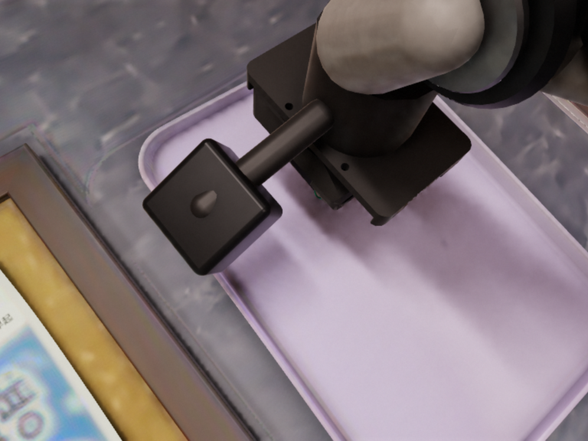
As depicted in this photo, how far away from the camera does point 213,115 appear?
1.078ft

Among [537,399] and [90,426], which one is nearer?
[90,426]

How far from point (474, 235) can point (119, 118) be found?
26.9cm

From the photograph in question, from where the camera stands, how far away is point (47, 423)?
9.43 inches

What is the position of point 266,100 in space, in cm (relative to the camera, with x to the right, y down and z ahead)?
(-1.3, -5.8, 21.8)

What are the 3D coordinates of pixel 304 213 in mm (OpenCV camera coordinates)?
(7, -4, 309)

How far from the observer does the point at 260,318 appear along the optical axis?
0.281 m

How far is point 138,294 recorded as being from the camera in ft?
0.869

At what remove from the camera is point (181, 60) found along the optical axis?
349 mm

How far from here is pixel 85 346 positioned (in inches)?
10.13

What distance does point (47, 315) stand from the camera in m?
0.262

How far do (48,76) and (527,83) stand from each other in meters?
0.335

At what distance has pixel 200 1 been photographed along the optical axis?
0.372 m

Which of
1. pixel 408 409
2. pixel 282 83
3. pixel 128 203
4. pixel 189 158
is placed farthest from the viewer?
pixel 128 203

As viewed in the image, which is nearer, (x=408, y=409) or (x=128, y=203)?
(x=408, y=409)

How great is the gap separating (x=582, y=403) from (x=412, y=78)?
27.6 cm

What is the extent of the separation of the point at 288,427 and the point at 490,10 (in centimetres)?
24.3

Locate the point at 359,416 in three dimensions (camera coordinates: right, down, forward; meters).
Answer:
(0.040, 0.118, 0.266)

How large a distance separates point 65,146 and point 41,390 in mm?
160

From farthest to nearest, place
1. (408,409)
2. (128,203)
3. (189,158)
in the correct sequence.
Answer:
1. (128,203)
2. (408,409)
3. (189,158)

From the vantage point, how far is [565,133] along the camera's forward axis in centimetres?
35.9

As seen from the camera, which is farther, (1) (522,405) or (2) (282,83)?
(1) (522,405)

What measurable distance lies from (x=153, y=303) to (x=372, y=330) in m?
0.140
